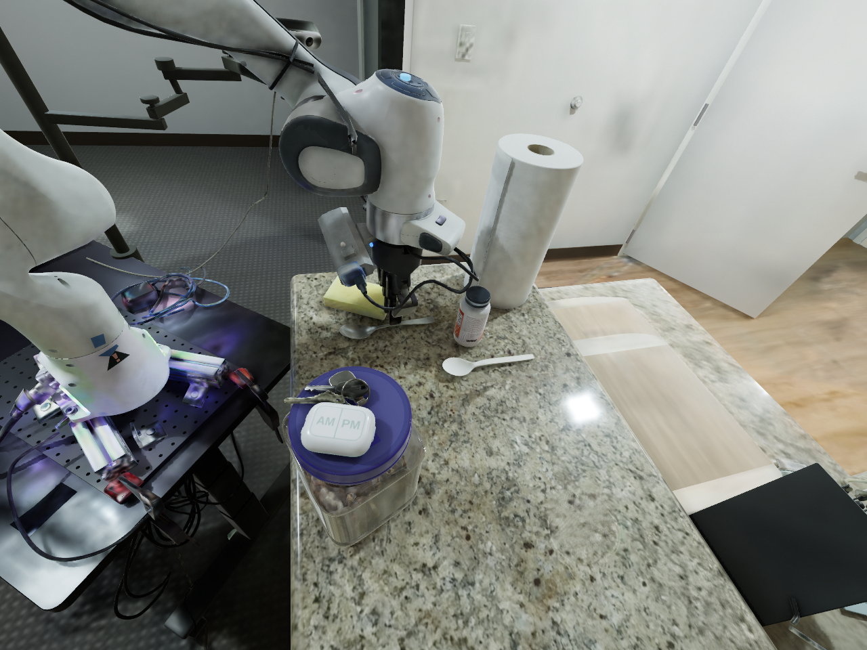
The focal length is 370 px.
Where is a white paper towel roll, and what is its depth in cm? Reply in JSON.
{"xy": [518, 177], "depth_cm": 54.7}
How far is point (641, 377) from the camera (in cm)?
75.9
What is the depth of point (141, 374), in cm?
65.5
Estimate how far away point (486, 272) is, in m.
0.683
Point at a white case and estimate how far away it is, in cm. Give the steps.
Position in the image: (335, 418)
Endpoints: (304, 424), (374, 434)
Size in pixels = √((374 - 304)² + (434 - 424)²) = 71 px
Physical size ≈ 6.0 cm
Depth = focal length × physical size / size in pixels = 370 × 6.0 / 71 = 31.3 cm
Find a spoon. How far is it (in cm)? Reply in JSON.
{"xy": [454, 367], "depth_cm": 61.2}
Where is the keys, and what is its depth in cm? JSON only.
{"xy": [347, 389], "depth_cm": 35.2}
